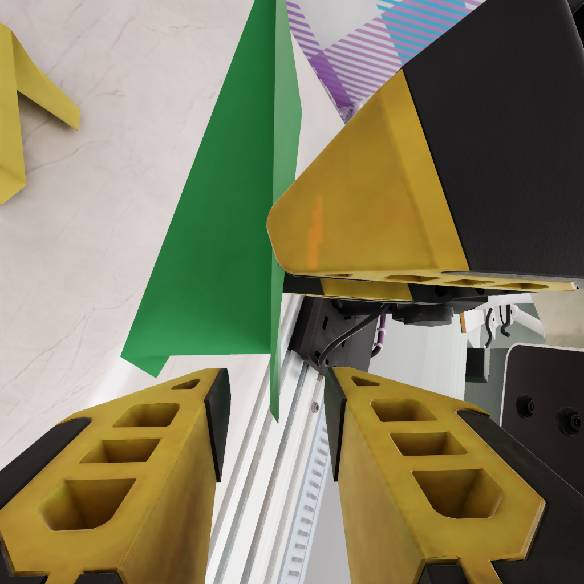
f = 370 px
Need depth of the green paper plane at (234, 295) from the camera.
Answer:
5.6 in
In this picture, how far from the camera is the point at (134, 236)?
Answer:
10.2 in
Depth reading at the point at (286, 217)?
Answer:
3.1 in
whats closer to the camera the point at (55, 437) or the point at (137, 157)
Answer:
the point at (55, 437)
